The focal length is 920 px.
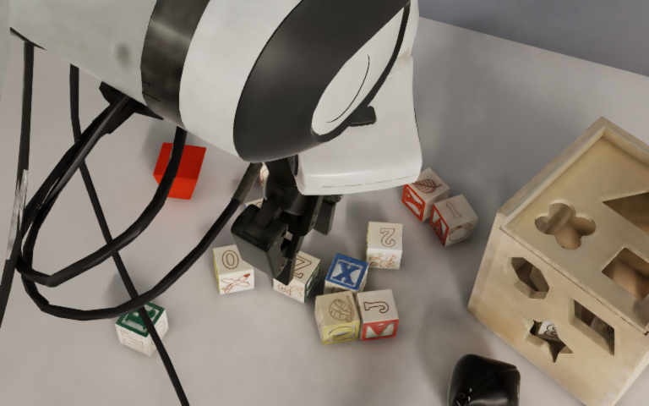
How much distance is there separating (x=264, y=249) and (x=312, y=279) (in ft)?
0.792

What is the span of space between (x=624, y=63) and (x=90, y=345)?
2.013ft

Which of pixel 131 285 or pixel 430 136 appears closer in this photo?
pixel 131 285

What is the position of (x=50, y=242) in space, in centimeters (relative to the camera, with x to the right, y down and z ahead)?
(-24.4, 3.5, 81.8)

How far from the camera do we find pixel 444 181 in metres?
0.878

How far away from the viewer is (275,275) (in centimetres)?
58.8

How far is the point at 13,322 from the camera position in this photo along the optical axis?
76.7cm

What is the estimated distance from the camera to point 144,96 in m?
0.375

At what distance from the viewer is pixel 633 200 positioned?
29.92 inches

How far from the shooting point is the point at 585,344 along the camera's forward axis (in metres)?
0.695

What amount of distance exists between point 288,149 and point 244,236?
17.8cm

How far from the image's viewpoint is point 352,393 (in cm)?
74.0

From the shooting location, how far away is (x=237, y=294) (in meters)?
0.792

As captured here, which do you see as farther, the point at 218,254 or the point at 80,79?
the point at 80,79

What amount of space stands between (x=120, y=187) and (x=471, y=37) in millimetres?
414

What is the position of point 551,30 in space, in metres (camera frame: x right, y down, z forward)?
(0.240, -0.182, 0.974)

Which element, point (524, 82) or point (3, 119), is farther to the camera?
point (524, 82)
